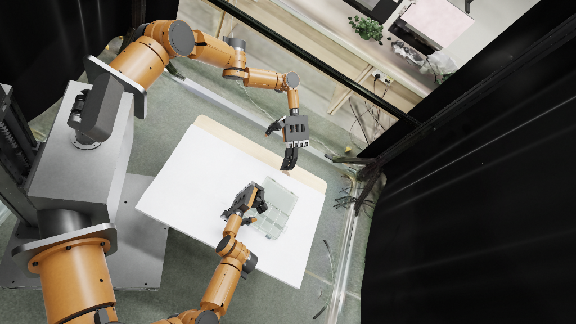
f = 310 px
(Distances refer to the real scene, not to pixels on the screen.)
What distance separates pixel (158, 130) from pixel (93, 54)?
63cm
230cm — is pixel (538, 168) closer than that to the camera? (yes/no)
yes
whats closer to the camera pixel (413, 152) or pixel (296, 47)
pixel (296, 47)
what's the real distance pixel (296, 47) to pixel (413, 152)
122cm
